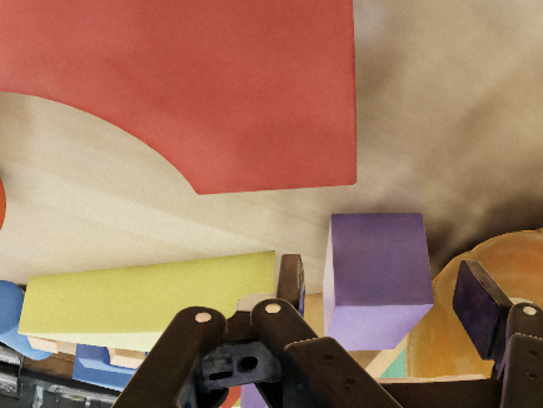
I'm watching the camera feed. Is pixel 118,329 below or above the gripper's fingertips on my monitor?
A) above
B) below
B
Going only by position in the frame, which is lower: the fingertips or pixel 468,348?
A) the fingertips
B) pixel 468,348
B
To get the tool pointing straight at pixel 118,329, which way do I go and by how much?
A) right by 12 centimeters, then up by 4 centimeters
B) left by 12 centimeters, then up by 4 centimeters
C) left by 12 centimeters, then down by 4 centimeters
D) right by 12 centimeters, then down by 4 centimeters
C
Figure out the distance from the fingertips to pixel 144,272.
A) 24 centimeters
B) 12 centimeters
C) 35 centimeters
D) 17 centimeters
B
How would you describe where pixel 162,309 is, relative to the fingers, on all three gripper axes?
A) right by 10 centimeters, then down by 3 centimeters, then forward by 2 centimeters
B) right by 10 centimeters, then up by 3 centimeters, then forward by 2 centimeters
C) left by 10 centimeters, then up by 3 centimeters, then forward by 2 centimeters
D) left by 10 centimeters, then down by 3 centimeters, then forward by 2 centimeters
D
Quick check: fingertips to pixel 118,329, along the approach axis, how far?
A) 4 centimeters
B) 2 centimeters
B
